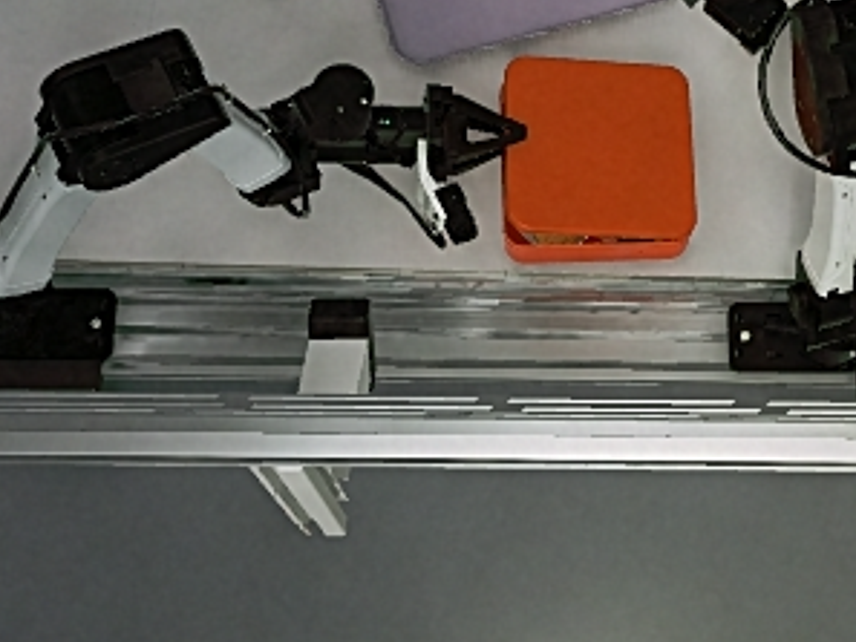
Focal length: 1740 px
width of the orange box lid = 0.6 ft
